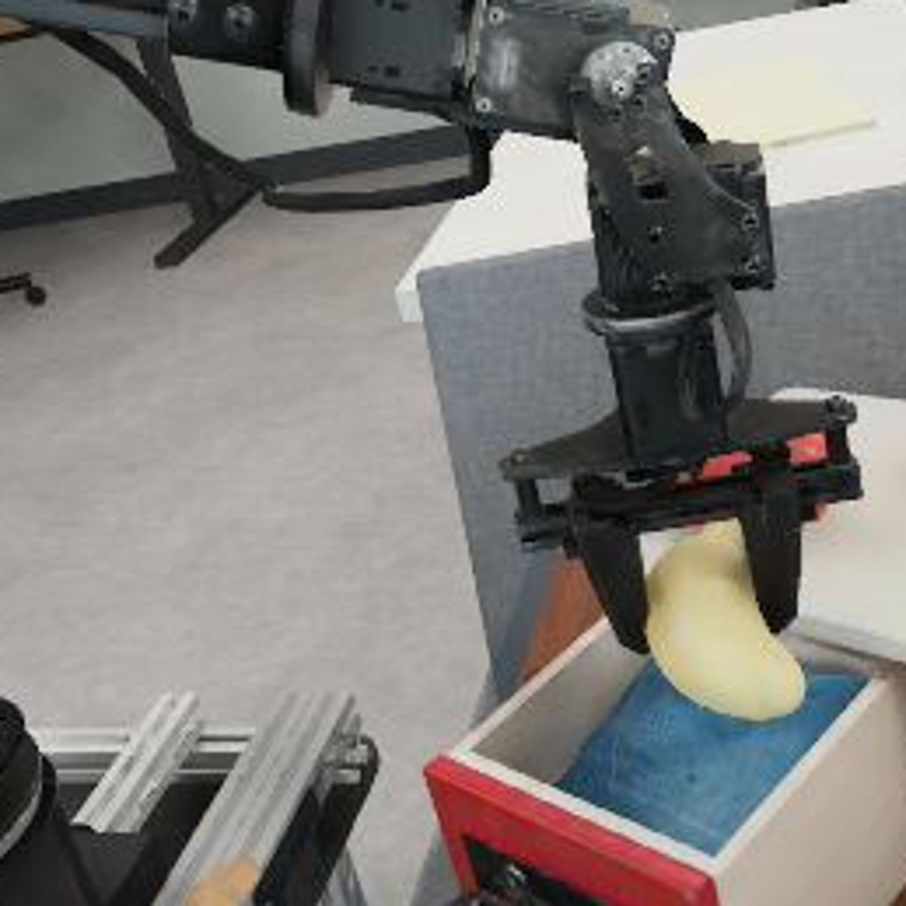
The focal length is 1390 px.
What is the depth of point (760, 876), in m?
0.41
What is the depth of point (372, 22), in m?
0.34
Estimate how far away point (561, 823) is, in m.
0.42
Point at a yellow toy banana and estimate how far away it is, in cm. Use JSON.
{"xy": [732, 666], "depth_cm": 37.6}
